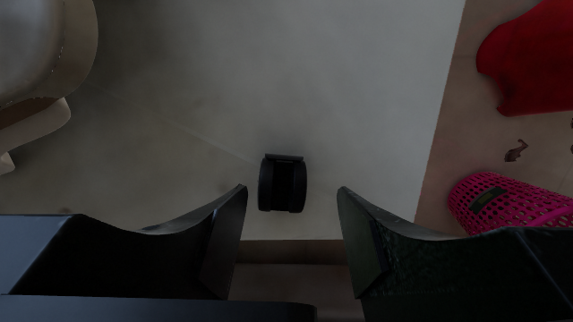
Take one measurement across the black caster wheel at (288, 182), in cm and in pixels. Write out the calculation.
Actual size ≈ 3.4 cm
Edges: (258, 182), (306, 183)
Apparent size = √((306 − 258)² + (183 − 182)²) = 48 px
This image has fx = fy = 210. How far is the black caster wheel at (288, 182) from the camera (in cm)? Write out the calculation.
Distance from the camera = focal length × actual size / apparent size = 210 × 3.4 / 48 = 14.9 cm
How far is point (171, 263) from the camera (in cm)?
6.4
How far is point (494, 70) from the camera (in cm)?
52.4
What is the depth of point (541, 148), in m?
0.63
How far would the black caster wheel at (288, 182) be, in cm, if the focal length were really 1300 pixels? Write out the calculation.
Distance from the camera = focal length × actual size / apparent size = 1300 × 3.4 / 48 = 92.1 cm
